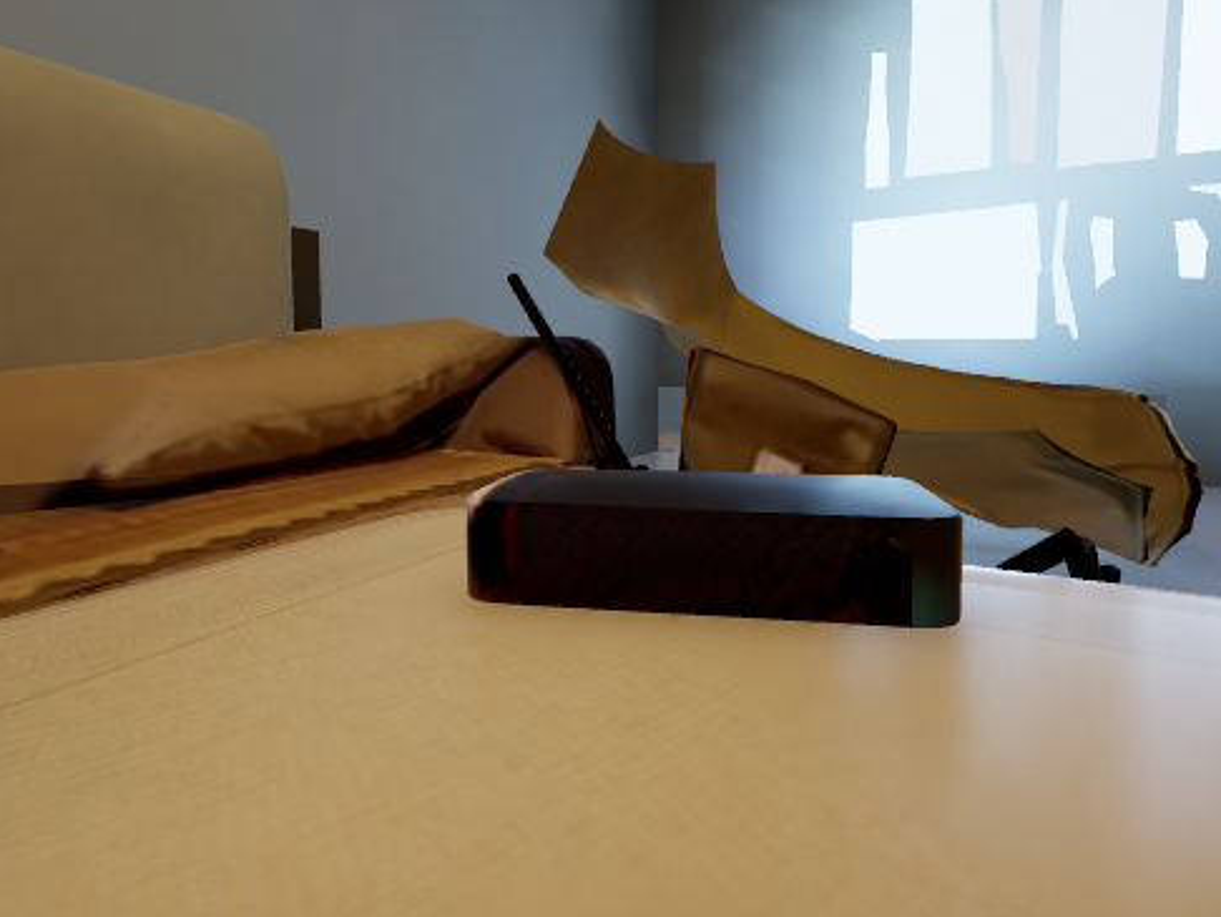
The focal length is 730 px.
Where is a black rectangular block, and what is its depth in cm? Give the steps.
Location: (830, 523)
Endpoints: (467, 540), (962, 553)
Span in pixels = sqrt((962 - 467)**2 + (553 - 540)**2) = 495 px
True span ~ 10.3 cm
Depth = focal length * true span / span in pixels = 730 * 10.3 / 495 = 15.2 cm
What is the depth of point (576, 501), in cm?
16.1
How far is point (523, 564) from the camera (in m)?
0.160
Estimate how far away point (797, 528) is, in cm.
14.9
